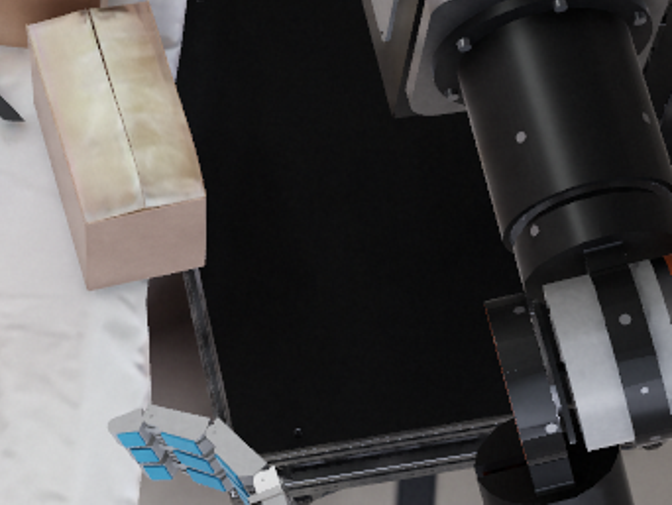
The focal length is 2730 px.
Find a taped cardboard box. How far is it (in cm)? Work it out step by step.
Pixel: (75, 75)
Opposite edges: (81, 9), (157, 276)
Apparent span = sqrt((157 - 81)^2 + (276 - 9)^2) = 278 px
Physical span ≈ 25.7 cm
Depth = focal length * physical span / apparent span = 2730 * 25.7 / 278 = 252.4 cm
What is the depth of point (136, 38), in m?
2.49
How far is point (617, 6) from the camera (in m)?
2.02
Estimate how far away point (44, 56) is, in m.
2.49
